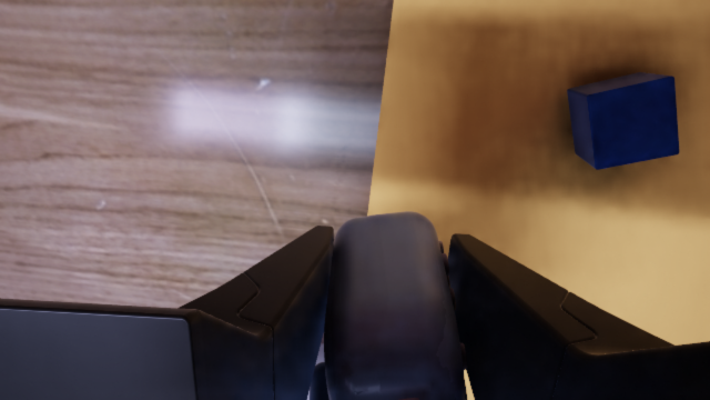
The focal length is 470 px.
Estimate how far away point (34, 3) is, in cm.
19.5
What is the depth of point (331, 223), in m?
0.205
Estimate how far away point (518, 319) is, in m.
0.071
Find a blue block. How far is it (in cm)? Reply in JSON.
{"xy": [645, 125], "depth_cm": 14.7}
